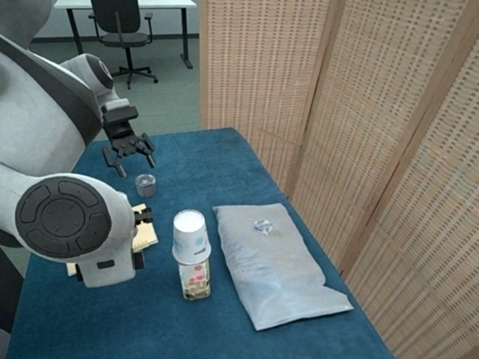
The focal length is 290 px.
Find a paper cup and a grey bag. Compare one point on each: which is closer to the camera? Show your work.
Paper cup: at (187, 229), depth ≈ 48.9 cm
Grey bag: at (294, 277), depth ≈ 63.6 cm
Comparison: 48.9 < 63.6
Closer to the camera: paper cup
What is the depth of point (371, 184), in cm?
104.0
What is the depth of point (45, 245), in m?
0.24
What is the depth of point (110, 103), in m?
0.76
